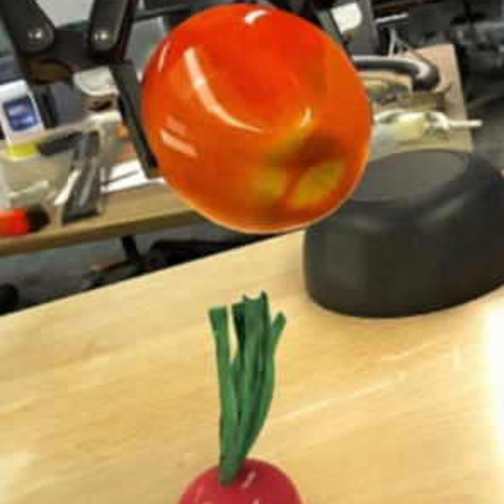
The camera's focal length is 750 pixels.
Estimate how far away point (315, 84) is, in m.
0.230
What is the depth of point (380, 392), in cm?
39.7
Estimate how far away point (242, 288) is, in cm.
56.0
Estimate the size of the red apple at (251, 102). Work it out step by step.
Real size ≈ 7.8 cm
Edge pixels: (220, 7), (294, 229)
Size in the image = √((294 − 220)² + (229 − 7)²) = 234 px
